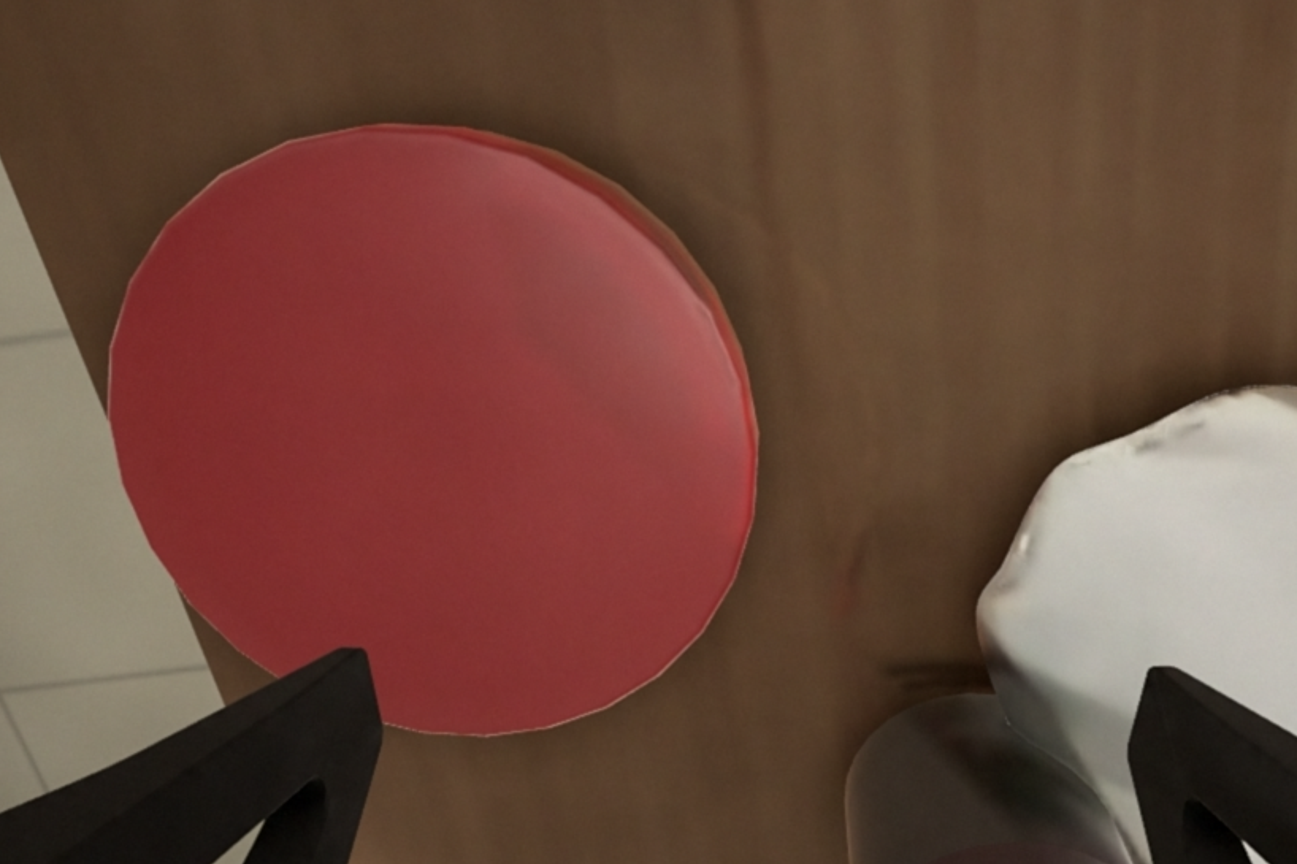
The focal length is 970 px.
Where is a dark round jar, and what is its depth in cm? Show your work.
Location: (971, 776)
Edges: (846, 837), (1093, 790)
Apparent size = √((1093 − 846)² + (837 − 790)²) = 251 px
True size ≈ 4.9 cm
Depth = focal length × true size / apparent size = 970 × 4.9 / 251 = 18.9 cm
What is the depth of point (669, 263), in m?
0.150
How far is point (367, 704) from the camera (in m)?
0.111
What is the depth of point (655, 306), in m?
0.152
